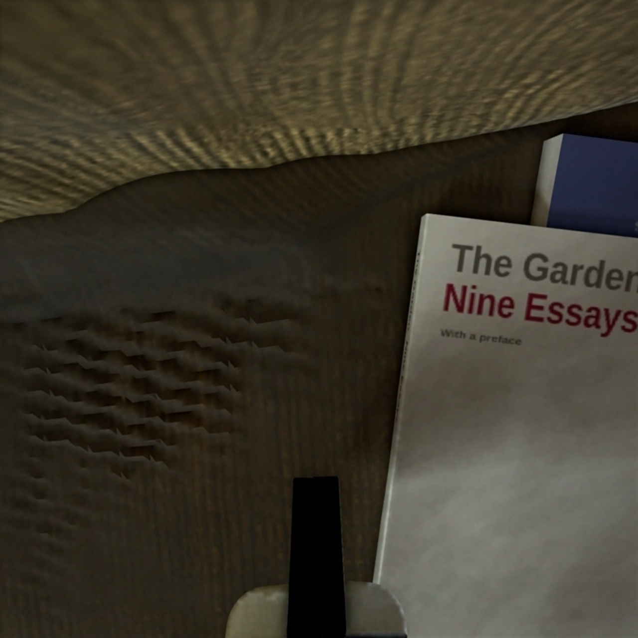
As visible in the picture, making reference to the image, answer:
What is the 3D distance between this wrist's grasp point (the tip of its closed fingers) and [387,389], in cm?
3.9

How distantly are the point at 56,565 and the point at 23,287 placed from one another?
95 millimetres

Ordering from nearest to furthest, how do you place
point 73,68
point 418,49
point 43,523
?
point 73,68 < point 418,49 < point 43,523

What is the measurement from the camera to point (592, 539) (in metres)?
0.135

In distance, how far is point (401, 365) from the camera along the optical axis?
0.450 feet

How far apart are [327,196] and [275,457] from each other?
0.083 m

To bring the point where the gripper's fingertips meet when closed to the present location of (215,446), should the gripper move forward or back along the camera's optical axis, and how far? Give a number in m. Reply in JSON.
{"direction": "forward", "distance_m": 0.023}

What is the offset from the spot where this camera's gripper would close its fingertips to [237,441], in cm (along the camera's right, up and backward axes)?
(-2.6, 1.0, -2.2)

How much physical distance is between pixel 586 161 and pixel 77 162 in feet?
0.455

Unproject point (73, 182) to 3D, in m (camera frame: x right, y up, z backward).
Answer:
(-0.062, 0.034, -0.111)

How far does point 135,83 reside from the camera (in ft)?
0.205

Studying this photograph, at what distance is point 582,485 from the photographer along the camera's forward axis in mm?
133

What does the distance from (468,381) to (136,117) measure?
107 millimetres

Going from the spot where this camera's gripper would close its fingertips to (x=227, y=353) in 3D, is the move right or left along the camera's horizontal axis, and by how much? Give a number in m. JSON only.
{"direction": "left", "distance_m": 0.029}

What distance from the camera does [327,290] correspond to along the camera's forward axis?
0.138 metres

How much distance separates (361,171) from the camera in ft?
0.439

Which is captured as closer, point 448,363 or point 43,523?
point 448,363

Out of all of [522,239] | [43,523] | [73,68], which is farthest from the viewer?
[43,523]

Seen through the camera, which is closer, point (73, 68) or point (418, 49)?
point (73, 68)

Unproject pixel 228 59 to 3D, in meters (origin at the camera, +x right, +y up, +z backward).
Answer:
(-0.014, 0.040, -0.067)

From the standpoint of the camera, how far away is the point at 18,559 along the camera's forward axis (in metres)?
0.150

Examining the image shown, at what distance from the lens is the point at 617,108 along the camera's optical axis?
0.138 m

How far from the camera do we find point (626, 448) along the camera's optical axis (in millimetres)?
132

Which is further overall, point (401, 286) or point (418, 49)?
point (401, 286)

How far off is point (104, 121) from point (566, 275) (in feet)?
0.398

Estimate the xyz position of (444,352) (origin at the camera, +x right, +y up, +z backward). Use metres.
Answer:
(0.037, -0.010, -0.129)

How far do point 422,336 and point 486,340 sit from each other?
0.73 inches
